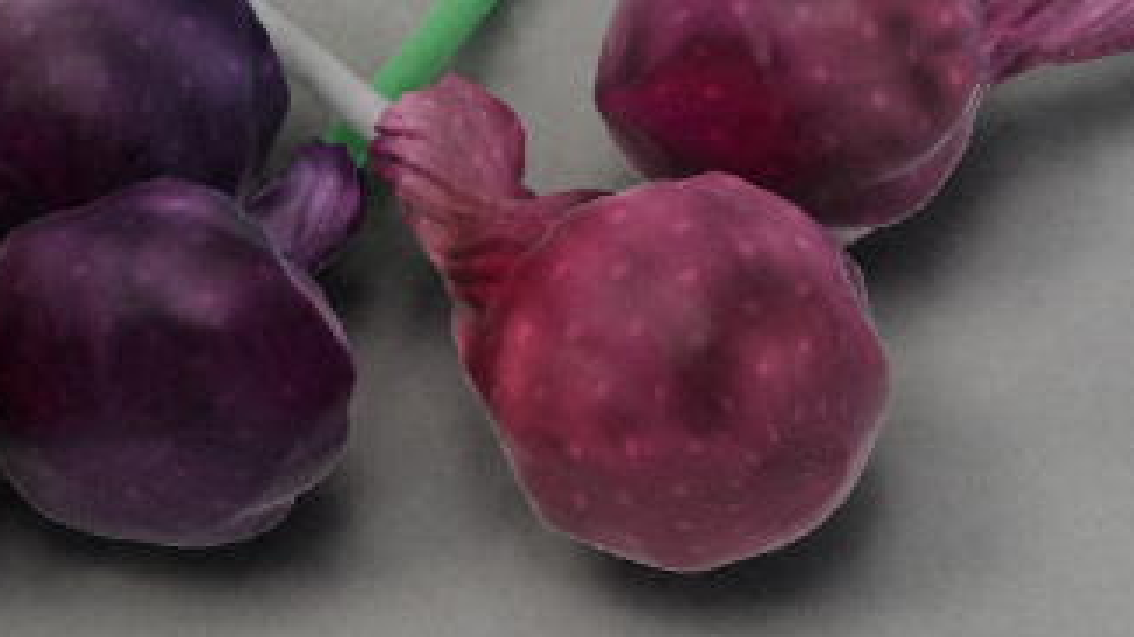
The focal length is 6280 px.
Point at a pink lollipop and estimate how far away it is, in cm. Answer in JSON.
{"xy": [638, 348], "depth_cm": 40.9}
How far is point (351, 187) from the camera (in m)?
0.437
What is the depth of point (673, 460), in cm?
40.9
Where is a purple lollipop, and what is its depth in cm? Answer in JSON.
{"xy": [180, 299], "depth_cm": 40.9}
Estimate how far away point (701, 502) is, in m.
0.410
